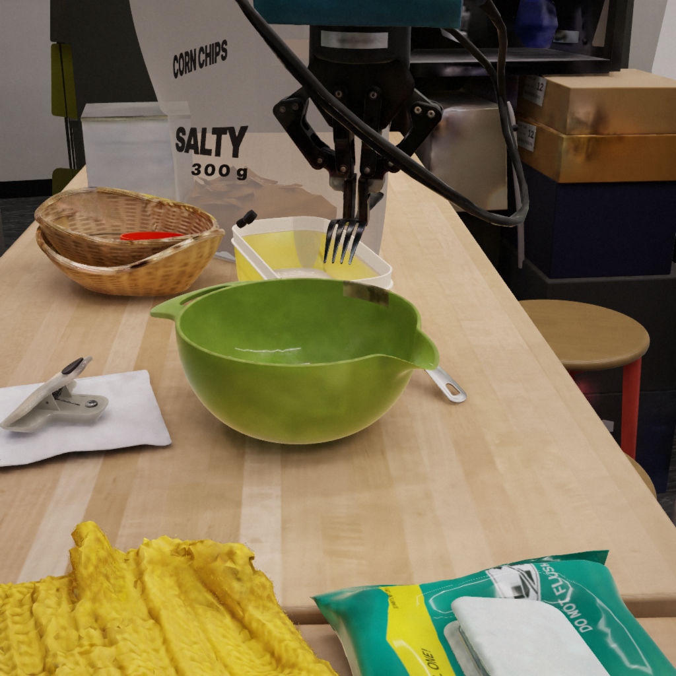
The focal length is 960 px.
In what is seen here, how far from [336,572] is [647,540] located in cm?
20.3

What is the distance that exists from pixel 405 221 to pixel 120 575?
0.917 m

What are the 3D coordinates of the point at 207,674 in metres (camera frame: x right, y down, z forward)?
(-0.061, 0.157, 0.448)

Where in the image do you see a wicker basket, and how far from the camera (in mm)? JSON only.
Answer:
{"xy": [144, 278], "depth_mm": 1003}

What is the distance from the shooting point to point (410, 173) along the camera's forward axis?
570mm

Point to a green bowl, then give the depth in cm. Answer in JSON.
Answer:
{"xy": [296, 362], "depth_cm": 82.3}

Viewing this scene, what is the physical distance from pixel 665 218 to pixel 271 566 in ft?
6.279

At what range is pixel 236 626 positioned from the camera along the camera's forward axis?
0.496 m

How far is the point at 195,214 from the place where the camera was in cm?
110.8

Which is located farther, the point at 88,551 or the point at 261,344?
the point at 261,344

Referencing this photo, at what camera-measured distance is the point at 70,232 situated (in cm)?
100.4

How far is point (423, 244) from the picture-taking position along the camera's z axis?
4.042ft

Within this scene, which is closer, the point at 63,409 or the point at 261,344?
the point at 63,409

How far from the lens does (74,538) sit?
0.496m

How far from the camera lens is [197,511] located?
2.111ft

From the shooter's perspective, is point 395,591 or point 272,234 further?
point 272,234

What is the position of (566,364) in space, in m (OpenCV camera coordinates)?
(0.409, 0.048, 1.717)

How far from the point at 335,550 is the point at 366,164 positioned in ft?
0.967

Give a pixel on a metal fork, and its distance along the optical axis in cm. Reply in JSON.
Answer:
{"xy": [357, 237], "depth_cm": 69.1}

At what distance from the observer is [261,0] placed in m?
0.609
